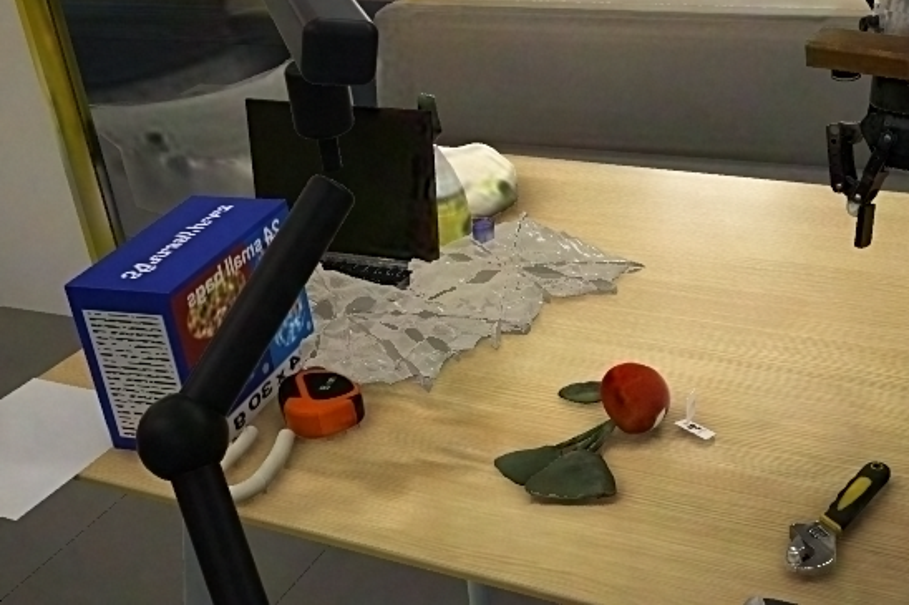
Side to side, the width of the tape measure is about 0.09 m.
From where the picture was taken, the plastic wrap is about 1.66 m away.
